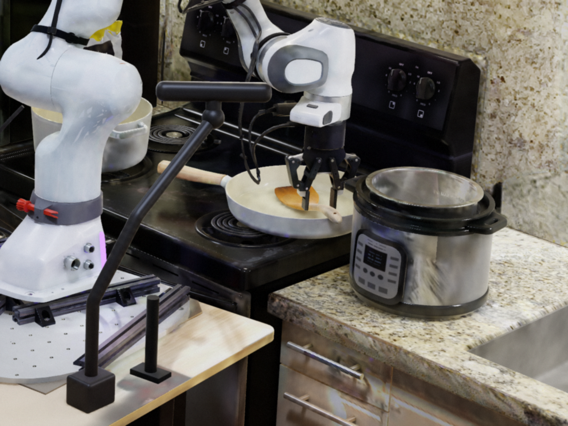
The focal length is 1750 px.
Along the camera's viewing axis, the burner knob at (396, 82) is 3.49 meters out.
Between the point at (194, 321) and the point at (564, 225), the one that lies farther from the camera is the point at (564, 225).
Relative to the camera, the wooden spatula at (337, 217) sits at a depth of 3.15 meters.
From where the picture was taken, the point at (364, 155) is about 3.64 meters away.
